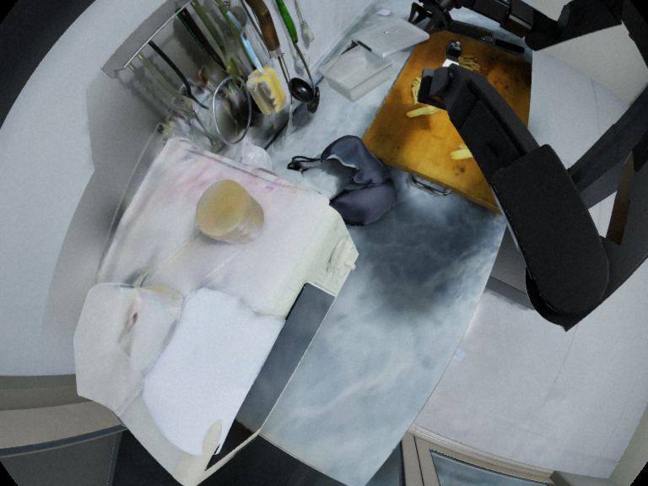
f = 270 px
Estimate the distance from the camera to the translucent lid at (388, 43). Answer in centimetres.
About 52.5 cm
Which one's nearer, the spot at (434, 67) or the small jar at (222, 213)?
The small jar at (222, 213)
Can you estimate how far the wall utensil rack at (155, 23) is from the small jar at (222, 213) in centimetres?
About 33.8 cm
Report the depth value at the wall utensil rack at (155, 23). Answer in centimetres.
About 25.0 cm
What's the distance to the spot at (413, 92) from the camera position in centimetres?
About 56.1 cm
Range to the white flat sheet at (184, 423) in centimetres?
About 24.4 cm
